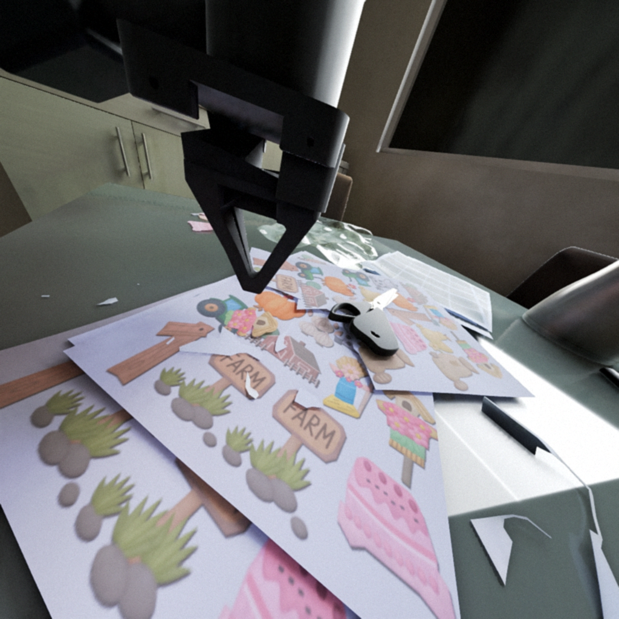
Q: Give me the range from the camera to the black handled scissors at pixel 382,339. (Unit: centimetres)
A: 16.7 cm
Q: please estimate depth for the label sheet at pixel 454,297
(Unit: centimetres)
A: 35.6 cm
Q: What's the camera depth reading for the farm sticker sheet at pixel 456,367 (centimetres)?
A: 18.3 cm
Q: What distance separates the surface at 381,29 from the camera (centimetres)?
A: 107.0 cm
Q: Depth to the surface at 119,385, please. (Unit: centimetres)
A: 9.5 cm
